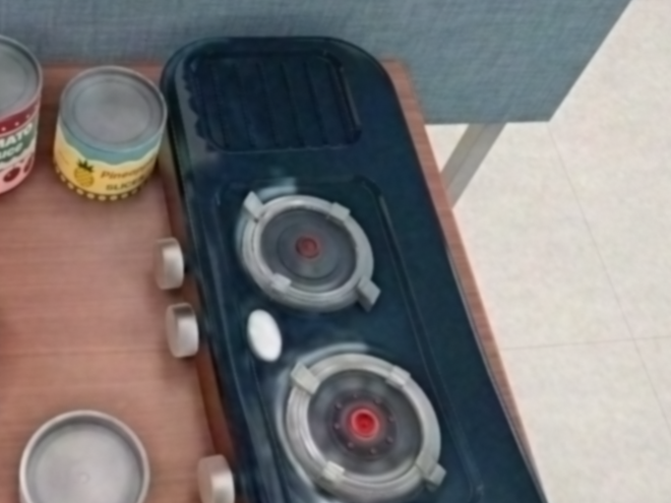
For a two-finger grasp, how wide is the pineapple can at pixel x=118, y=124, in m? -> The pineapple can at pixel x=118, y=124 measures 0.063 m across.
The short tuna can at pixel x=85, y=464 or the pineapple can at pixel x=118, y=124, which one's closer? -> Of the pineapple can at pixel x=118, y=124 and the short tuna can at pixel x=85, y=464, the lower depth value goes to the short tuna can.
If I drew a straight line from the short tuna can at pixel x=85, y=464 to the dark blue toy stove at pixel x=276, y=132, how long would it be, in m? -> The estimated distance from the dark blue toy stove at pixel x=276, y=132 to the short tuna can at pixel x=85, y=464 is 0.237 m.
